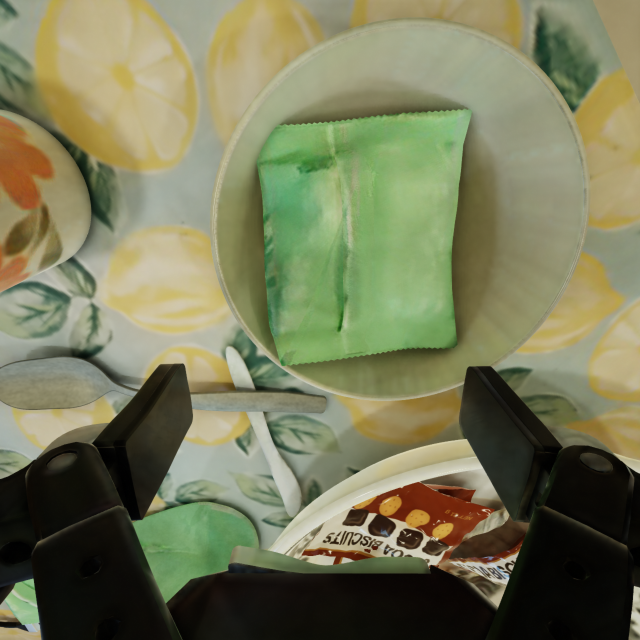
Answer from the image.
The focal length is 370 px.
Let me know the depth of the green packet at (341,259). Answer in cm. roughly 15 centimeters
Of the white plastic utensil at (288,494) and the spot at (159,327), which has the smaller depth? the spot at (159,327)
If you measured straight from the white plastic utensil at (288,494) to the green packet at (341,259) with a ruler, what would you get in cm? roughly 21 centimeters
